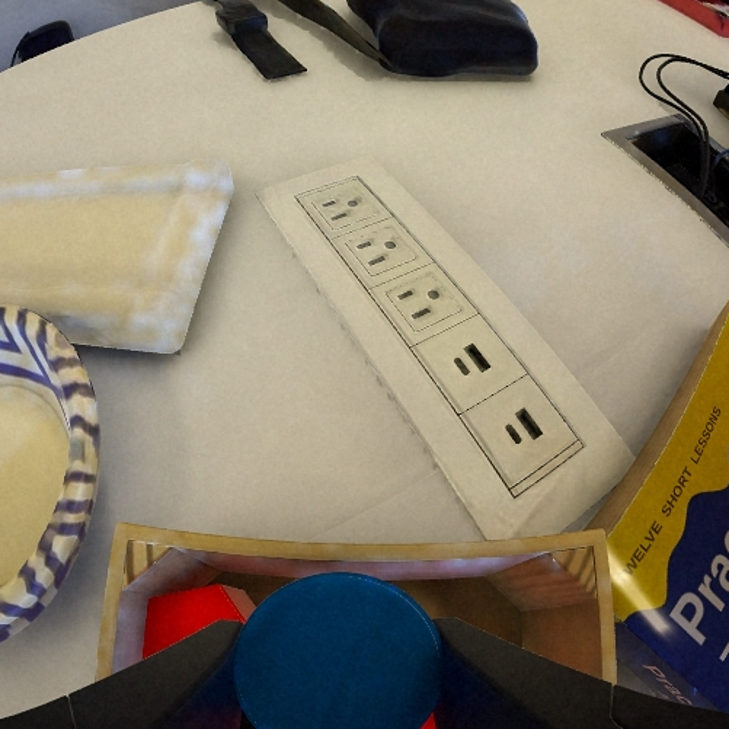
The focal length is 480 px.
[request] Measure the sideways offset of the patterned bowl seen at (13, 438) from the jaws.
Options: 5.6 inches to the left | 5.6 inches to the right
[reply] 5.6 inches to the left
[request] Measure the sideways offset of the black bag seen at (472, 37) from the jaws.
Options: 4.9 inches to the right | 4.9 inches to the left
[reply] 4.9 inches to the right
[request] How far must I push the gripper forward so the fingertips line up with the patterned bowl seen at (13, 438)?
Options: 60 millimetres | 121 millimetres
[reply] 121 millimetres
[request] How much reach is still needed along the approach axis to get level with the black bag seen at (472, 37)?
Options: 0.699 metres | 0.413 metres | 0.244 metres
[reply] 0.244 metres
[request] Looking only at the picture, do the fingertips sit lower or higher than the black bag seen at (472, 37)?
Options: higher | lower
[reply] lower
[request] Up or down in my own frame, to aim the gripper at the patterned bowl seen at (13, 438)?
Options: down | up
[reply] up
